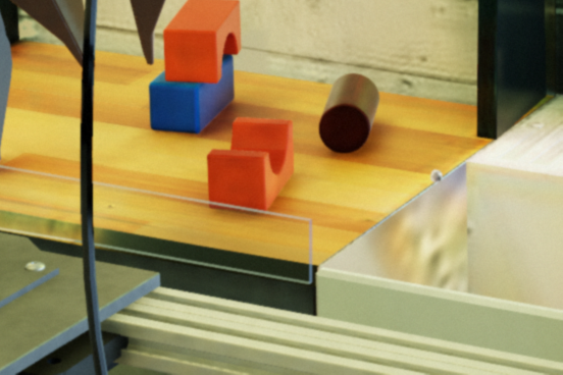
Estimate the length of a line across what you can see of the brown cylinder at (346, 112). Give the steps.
Actual size ~ 2.7 cm
Endpoints: (325, 105), (373, 121)
Size in the image = sqrt((373 - 325)**2 + (121 - 105)**2) = 51 px
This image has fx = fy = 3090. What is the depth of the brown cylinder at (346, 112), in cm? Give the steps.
Depth = focal length * actual size / size in the image = 3090 * 2.7 / 51 = 163.6 cm
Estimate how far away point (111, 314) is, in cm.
129.0
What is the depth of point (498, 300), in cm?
145.6
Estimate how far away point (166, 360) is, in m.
1.284
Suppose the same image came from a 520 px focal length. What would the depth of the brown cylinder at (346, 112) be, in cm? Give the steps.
Depth = focal length * actual size / size in the image = 520 * 2.7 / 51 = 27.5 cm
